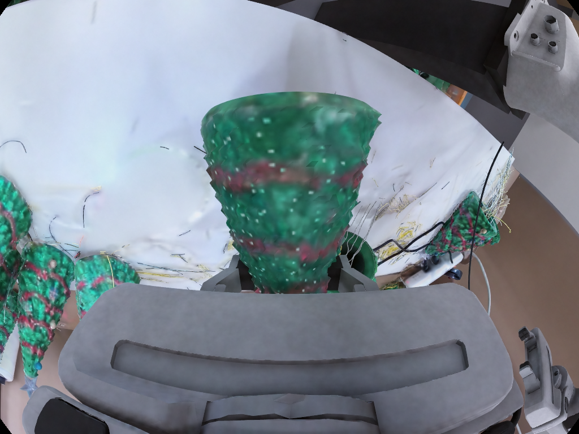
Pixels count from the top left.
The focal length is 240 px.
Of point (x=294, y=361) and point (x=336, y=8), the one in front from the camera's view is point (x=294, y=361).
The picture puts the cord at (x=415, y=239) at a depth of 0.439 m.
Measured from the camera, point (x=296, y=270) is 0.126 m away.
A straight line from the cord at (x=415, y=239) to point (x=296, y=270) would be 0.400 m long.
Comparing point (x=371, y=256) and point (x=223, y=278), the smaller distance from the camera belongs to point (x=223, y=278).
